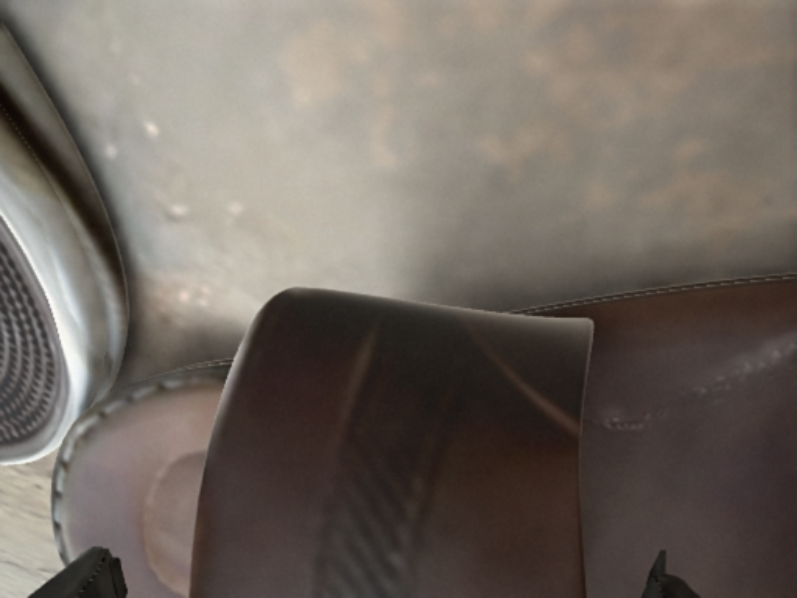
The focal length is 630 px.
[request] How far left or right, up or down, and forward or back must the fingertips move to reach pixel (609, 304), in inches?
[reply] The move is 1.8 in to the right, 0.7 in up and 2.3 in forward.
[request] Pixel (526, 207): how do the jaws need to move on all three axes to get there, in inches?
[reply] Approximately 1.1 in to the right, 1.4 in up and 2.7 in forward.
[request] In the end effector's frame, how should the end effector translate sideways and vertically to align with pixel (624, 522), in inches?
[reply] The alignment correction needed for pixel (624, 522) in the gripper's own frame is 2.0 in to the right and 0.9 in down.
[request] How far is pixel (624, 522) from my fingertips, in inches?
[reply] I'd put it at 2.6 in.
